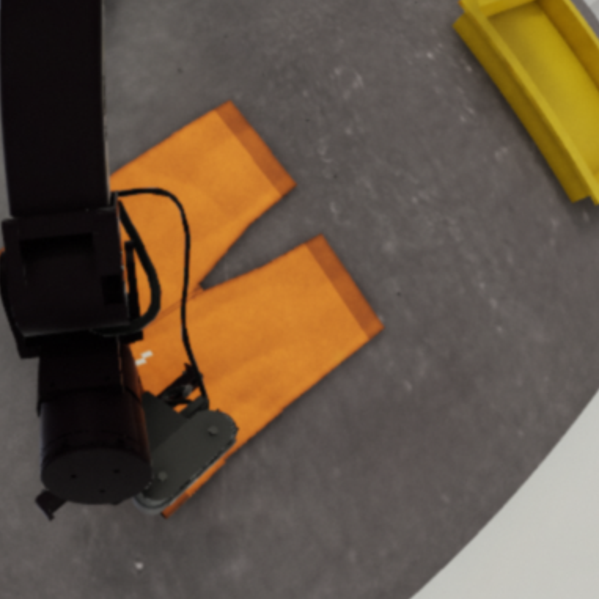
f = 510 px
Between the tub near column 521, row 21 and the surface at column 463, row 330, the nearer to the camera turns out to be the surface at column 463, row 330.
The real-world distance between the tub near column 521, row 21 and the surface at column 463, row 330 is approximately fifty-six centimetres.
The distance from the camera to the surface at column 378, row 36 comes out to sixty-three centimetres.
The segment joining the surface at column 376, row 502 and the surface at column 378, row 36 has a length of fifty-nine centimetres.
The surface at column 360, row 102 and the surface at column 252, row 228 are twenty-two centimetres apart.
